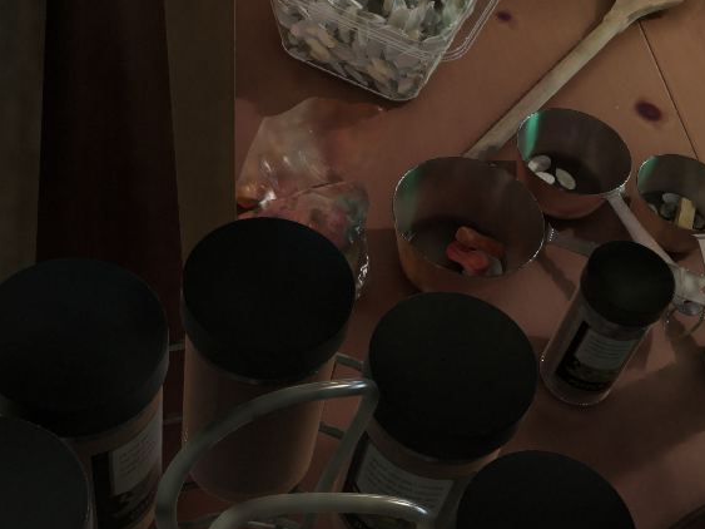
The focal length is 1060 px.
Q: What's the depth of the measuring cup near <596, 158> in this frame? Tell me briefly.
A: The camera is 0.645 metres from the measuring cup near <596, 158>.
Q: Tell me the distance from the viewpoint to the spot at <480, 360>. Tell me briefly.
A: Estimated at 0.263 metres.
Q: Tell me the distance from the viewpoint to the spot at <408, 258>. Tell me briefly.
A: The spot at <408, 258> sits about 0.556 metres away.
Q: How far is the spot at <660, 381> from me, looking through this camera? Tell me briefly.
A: The camera is 0.564 metres from the spot at <660, 381>.
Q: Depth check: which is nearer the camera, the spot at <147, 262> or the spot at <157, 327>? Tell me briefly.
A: The spot at <157, 327> is in front.
